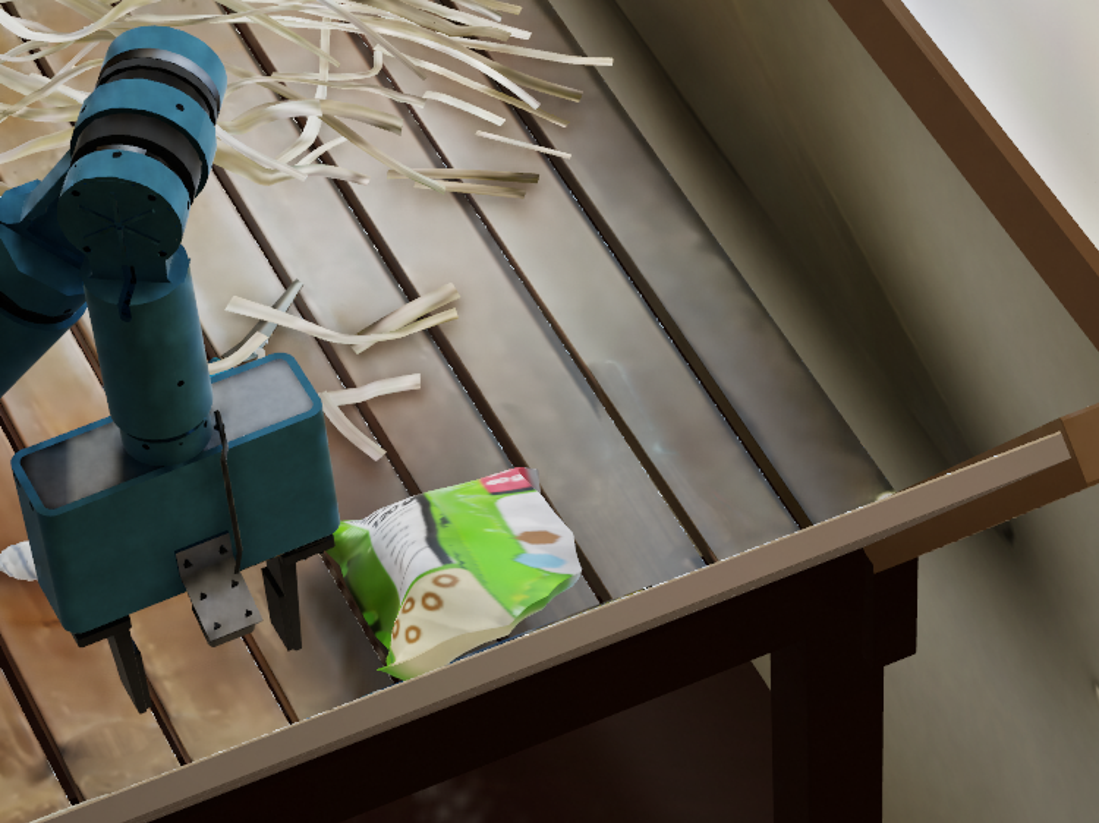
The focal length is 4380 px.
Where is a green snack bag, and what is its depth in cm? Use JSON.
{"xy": [450, 561], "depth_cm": 229.7}
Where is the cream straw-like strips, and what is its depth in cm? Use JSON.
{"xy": [399, 25], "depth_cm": 266.7}
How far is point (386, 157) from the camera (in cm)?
255.2
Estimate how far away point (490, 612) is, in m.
2.27
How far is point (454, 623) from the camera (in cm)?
226.8
